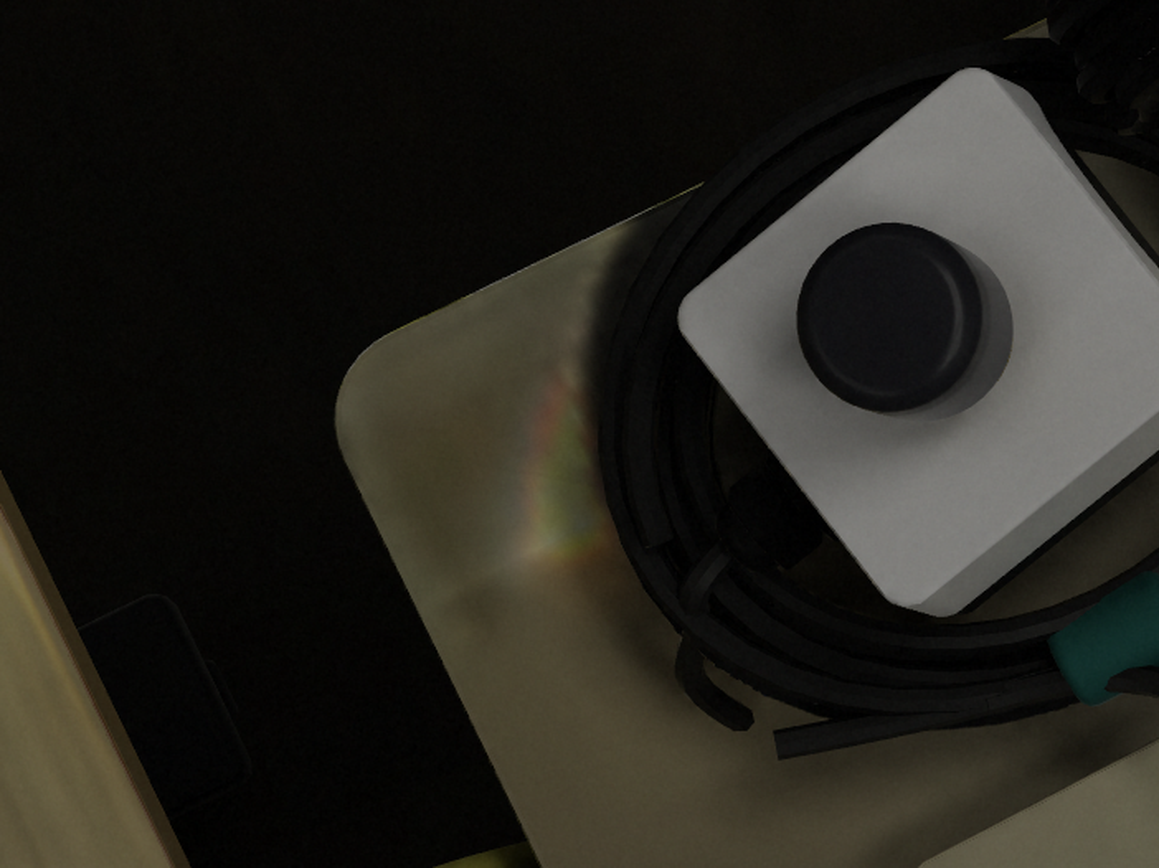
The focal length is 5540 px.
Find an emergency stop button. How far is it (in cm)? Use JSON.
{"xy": [1032, 375], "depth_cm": 103.3}
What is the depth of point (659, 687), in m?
1.13
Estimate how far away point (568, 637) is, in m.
1.13
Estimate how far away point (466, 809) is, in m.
1.92
